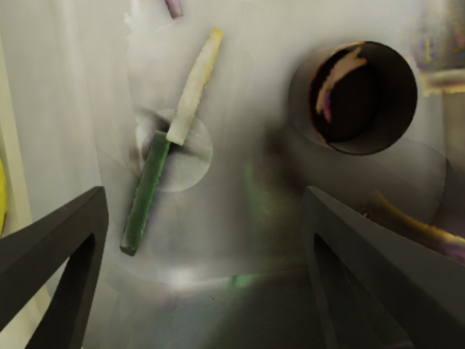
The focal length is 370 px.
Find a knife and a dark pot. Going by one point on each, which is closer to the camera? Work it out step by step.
Knife: at (206, 62), depth ≈ 25.8 cm
Dark pot: at (347, 87), depth ≈ 28.6 cm
Compare the depths: 25.8 < 28.6
Closer: knife
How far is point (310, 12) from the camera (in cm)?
28.5
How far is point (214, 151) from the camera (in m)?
0.29
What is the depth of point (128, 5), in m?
0.28
